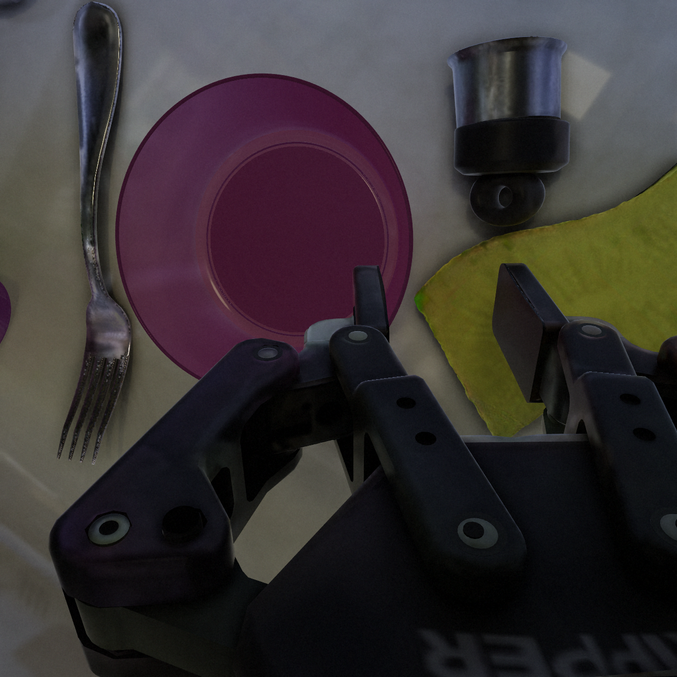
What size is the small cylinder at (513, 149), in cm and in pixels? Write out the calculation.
True size ≈ 6.3 cm
Opposite edges: (506, 38), (518, 224)
Size in pixels = √((518 − 506)² + (224 − 38)²) = 186 px
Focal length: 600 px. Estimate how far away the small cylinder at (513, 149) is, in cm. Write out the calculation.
Depth = focal length × true size / size in pixels = 600 × 6.3 / 186 = 20.3 cm
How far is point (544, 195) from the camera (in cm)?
22.4
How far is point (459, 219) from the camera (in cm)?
25.2
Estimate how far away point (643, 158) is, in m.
0.231
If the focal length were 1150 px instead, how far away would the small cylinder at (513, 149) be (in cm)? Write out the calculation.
Depth = focal length × true size / size in pixels = 1150 × 6.3 / 186 = 39.0 cm
